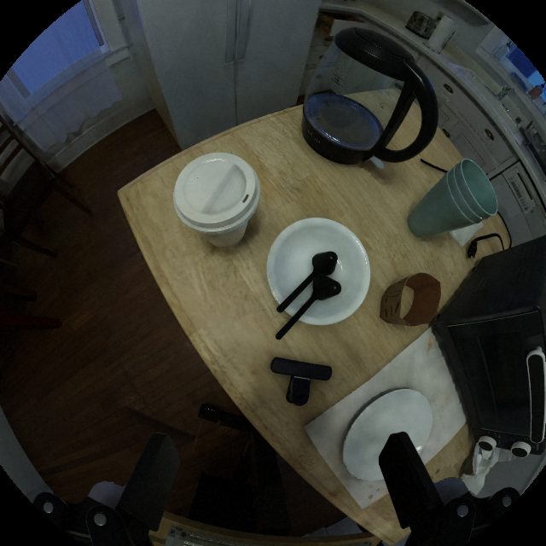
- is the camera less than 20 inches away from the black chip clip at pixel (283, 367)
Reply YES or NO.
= YES.
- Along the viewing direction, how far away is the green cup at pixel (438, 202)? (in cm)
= 26.1
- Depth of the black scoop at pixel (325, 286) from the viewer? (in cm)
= 28.0
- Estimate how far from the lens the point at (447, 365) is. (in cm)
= 31.6
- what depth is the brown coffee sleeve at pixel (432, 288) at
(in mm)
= 293
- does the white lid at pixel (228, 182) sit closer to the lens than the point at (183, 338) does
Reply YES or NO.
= YES.
